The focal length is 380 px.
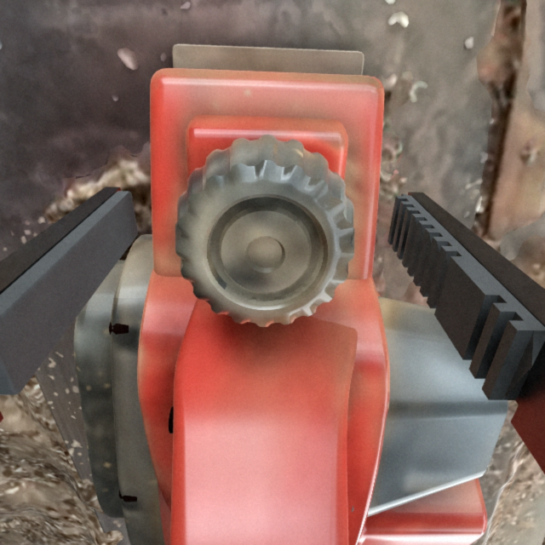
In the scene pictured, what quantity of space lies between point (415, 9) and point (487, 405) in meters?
0.140

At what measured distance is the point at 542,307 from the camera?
0.051 m

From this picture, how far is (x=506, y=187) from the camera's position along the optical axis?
0.165 meters

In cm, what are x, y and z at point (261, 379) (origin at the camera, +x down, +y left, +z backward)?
(2.9, 0.3, -10.5)

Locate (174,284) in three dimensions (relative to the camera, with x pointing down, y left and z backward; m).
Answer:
(0.004, 0.032, -0.126)

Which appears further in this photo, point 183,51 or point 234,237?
point 183,51

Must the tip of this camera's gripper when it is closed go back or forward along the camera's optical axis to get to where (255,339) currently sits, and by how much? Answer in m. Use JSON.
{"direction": "forward", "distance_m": 0.018}

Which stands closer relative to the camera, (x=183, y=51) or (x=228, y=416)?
(x=228, y=416)

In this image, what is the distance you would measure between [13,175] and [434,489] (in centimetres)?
20.4

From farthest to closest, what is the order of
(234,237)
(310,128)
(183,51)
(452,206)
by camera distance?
(452,206) → (183,51) → (310,128) → (234,237)

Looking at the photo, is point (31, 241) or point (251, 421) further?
point (251, 421)

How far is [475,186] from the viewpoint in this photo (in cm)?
17.1

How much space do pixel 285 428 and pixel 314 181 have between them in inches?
2.39

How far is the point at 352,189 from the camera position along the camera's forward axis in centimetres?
12.4

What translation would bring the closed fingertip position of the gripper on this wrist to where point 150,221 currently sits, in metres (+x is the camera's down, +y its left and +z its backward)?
(-0.008, 0.053, -0.076)

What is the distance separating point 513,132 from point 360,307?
0.102 metres

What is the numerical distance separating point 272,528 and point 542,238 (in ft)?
0.578

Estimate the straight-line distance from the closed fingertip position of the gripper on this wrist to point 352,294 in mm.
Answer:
46

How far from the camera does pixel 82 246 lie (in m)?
0.068

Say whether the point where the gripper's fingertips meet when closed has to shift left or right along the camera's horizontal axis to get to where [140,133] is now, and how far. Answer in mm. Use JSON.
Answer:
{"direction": "left", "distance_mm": 53}

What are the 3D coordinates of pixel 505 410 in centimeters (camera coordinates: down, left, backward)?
(4.0, -6.8, -11.2)

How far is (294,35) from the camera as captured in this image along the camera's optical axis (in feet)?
0.476

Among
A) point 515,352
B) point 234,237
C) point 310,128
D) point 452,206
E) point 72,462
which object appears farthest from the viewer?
point 72,462

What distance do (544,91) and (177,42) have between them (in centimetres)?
14.6

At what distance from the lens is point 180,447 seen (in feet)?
0.304

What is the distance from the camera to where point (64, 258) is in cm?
6.3

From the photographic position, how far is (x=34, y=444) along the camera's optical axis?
0.833 feet
